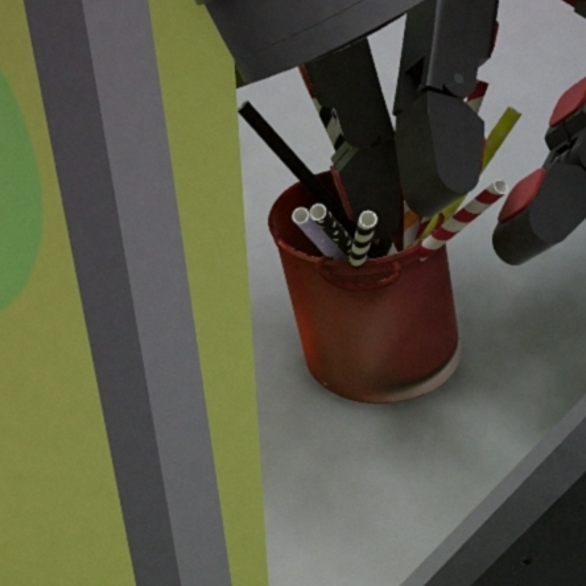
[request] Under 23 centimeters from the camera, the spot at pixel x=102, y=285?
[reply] No
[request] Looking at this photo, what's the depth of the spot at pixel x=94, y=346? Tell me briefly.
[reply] The depth is 43.7 centimeters.
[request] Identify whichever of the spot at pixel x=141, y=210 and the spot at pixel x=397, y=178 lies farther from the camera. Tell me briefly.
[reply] The spot at pixel x=397, y=178 is the more distant one.
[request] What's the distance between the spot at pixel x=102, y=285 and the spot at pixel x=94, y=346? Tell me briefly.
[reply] Around 2.4 centimeters.
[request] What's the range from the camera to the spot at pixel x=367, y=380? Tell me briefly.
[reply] Roughly 97.1 centimeters from the viewpoint.
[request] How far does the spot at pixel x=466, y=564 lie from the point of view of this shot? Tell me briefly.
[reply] 189.2 centimeters from the camera.
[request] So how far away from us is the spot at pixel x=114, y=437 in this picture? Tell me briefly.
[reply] I'd estimate 45.5 centimeters.
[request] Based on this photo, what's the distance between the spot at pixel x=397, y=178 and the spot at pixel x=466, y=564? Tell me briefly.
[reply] The distance is about 103.9 centimeters.
